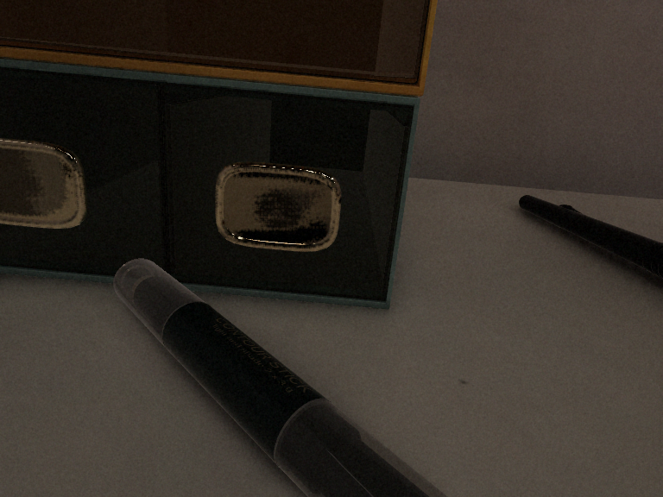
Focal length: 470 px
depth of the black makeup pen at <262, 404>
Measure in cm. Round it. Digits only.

10

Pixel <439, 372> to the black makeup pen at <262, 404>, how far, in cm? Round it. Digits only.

6

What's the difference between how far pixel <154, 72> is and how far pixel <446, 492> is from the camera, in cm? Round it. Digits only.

5

